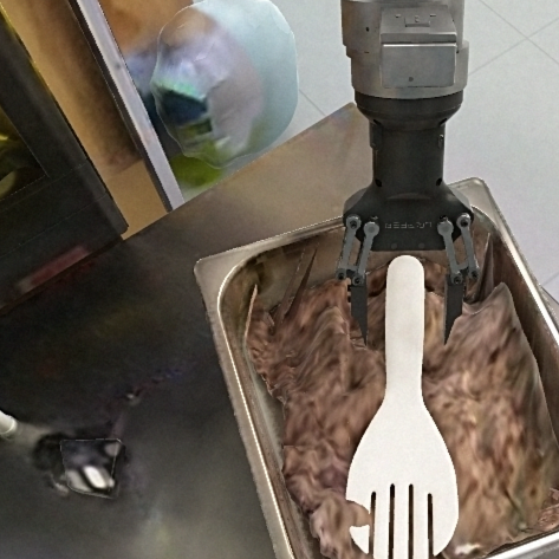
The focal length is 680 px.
Query: Along the viewing direction, how far away is point (293, 59)?
Result: 1669mm
Query: How far away from the viewer does the white slotted spatula seen at (401, 434) sit?
Result: 548mm
Query: Determine whether point (85, 182) is positioned at a distance of less than 400mm from the camera.
Result: No
Query: Does point (31, 164) lie farther from the camera than point (488, 65)?
Result: No
